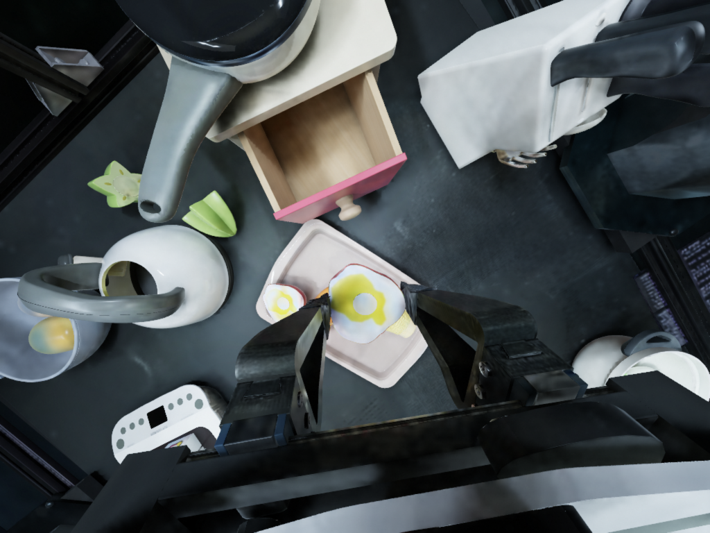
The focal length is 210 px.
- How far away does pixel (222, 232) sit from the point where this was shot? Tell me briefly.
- I'd say 25 cm.
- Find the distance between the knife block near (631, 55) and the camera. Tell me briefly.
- Maybe 10 cm.
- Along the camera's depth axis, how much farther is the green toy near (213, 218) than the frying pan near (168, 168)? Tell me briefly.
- Close to 12 cm.
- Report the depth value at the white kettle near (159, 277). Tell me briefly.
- Around 21 cm.
